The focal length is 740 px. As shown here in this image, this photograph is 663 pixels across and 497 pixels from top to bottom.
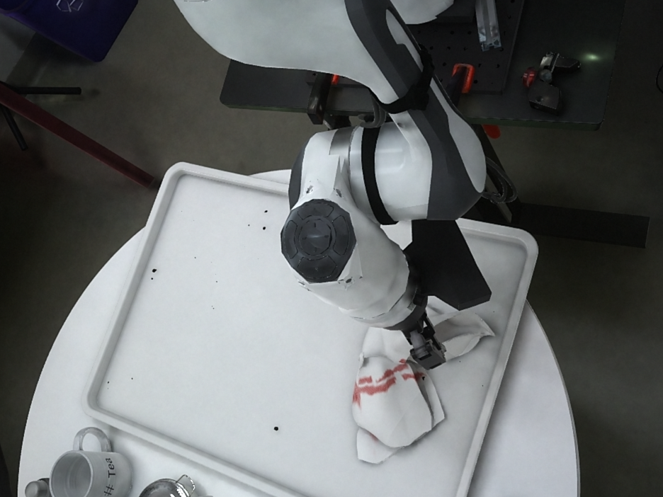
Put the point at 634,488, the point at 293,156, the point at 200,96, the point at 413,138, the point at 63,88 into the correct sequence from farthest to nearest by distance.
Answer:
the point at 63,88
the point at 200,96
the point at 293,156
the point at 634,488
the point at 413,138

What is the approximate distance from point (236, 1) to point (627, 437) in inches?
53.90

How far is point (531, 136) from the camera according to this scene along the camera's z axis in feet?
5.963

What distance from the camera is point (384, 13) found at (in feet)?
1.811

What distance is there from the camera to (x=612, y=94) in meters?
1.768

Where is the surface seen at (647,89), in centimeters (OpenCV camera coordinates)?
(74.1, -37.4, 173.8)

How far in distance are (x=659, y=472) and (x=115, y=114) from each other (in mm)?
1873

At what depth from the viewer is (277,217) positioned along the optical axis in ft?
3.874

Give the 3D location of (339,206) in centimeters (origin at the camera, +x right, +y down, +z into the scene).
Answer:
(0.7, -3.6, 63.1)

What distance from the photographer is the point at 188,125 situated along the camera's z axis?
2265mm

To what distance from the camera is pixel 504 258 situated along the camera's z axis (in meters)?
1.016

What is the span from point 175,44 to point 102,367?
1458 mm

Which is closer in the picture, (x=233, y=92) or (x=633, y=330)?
(x=233, y=92)

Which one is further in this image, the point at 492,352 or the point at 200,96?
the point at 200,96

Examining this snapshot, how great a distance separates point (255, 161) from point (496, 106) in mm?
1209

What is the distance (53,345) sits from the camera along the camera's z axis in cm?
129.6

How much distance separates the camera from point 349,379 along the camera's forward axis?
3.459 ft
